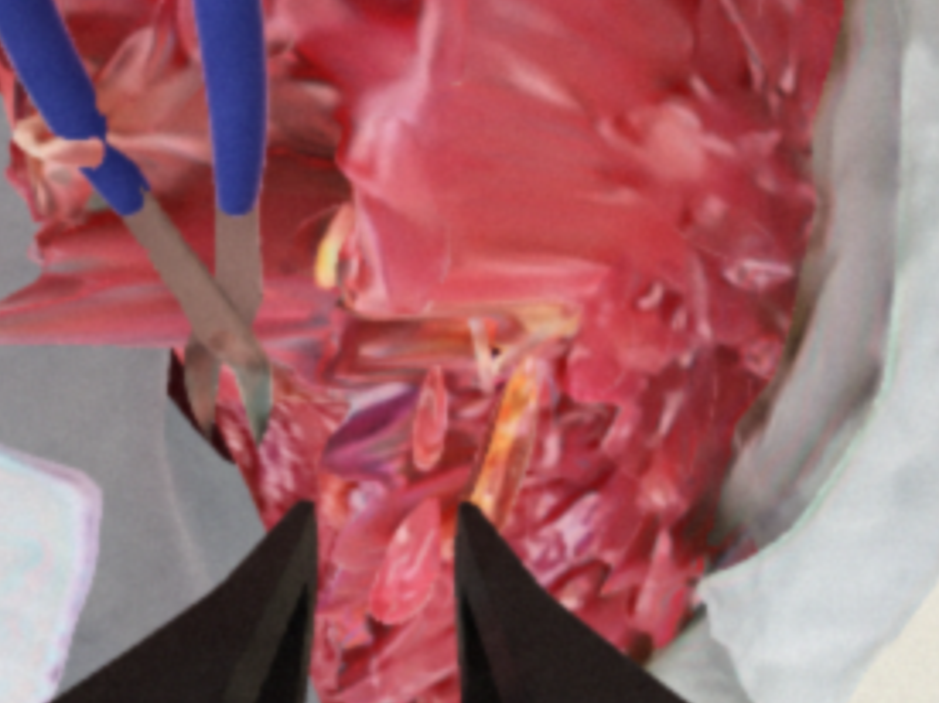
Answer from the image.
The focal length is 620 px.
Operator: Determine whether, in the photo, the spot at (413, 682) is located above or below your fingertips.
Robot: below
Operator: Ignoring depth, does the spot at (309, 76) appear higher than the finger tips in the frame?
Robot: yes
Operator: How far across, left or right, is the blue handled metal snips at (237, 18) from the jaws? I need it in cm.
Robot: left: 2.5 cm
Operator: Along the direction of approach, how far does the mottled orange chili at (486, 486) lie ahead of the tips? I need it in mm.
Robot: 109 mm
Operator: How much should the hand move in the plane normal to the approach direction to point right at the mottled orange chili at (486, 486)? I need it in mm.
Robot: right: 39 mm / down: 86 mm
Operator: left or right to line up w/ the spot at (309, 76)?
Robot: left
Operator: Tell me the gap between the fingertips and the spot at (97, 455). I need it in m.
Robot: 0.170 m
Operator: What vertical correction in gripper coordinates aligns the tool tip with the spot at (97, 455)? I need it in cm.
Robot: down: 7.0 cm
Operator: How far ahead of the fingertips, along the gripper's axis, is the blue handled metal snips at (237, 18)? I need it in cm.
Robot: 2.3 cm
